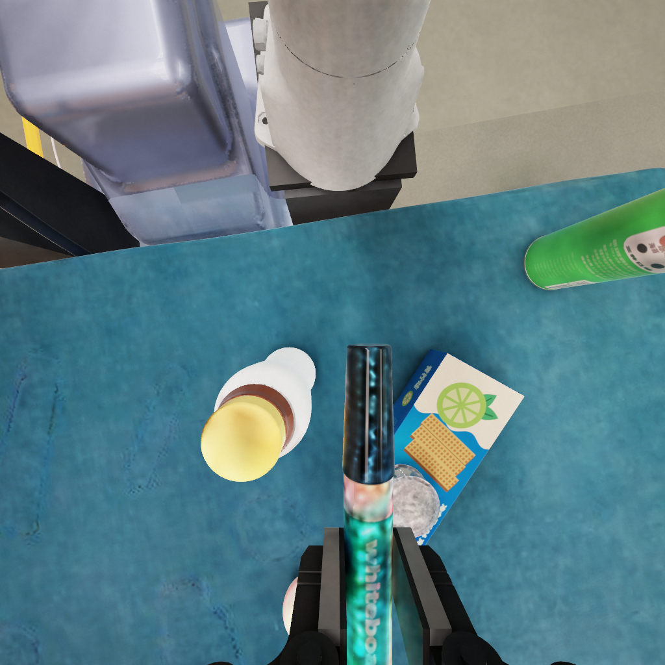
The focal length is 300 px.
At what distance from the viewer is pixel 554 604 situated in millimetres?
379

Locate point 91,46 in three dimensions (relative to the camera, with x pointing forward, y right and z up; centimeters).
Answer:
(31.4, -25.1, 29.8)

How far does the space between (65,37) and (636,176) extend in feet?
2.164

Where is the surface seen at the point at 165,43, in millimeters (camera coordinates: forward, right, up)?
(317, -175, 304)

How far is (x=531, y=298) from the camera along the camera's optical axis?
0.367m

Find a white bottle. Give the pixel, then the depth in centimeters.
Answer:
(297, 379), 20.2 centimeters

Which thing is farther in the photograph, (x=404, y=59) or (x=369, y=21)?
(x=404, y=59)

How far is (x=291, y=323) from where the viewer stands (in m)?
0.359

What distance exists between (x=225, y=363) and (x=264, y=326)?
6.4 centimetres

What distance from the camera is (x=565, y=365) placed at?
0.371 meters

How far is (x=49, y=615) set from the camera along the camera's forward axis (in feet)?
1.177

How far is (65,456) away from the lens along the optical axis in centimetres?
35.4

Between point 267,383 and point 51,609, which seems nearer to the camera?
point 267,383

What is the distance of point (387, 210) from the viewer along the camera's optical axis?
360mm

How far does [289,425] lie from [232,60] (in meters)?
0.625

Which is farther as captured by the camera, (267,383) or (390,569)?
(267,383)

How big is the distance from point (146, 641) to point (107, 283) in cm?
43.2

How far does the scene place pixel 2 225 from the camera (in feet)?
1.247

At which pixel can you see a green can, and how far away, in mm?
[619, 238], 247 mm
